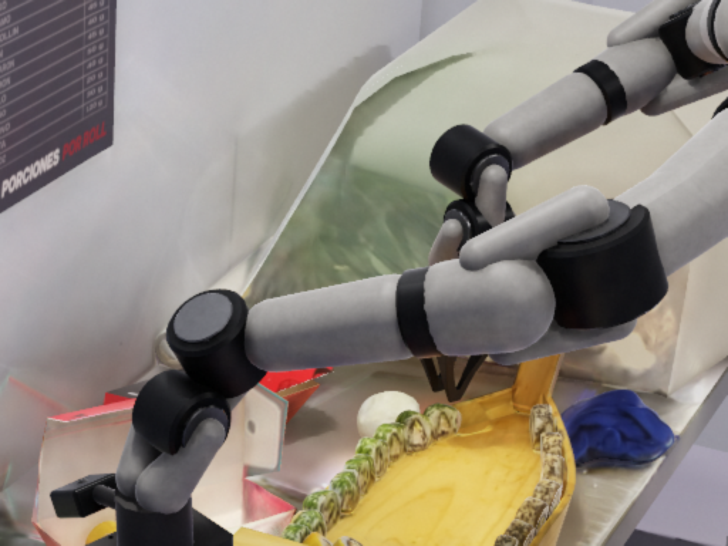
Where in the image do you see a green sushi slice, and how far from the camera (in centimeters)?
(450, 417), 237.7 centimeters

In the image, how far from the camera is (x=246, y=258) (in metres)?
2.821

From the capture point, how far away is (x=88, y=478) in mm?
1798

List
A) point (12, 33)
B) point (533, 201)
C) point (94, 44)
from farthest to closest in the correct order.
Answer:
1. point (533, 201)
2. point (94, 44)
3. point (12, 33)

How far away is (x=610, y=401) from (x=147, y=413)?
0.941 meters

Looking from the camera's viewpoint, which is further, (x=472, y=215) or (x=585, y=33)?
(x=585, y=33)

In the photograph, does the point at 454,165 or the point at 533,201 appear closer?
the point at 454,165

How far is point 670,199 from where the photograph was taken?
1644 millimetres

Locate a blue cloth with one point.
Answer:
(614,423)

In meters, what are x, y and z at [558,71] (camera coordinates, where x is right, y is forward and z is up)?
(0.214, 2.570, 0.222)

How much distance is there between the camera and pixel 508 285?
1.598 m

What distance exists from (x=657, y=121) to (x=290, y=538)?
0.693m

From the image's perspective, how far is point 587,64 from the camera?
231.9 cm

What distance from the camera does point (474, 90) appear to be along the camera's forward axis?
256.6 cm

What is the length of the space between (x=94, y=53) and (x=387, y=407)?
1.584ft

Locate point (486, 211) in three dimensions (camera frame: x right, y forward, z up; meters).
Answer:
(0.118, 2.245, 0.060)

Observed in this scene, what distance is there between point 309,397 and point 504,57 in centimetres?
43.9

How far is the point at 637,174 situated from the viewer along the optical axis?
2.532 metres

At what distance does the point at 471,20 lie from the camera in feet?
8.968
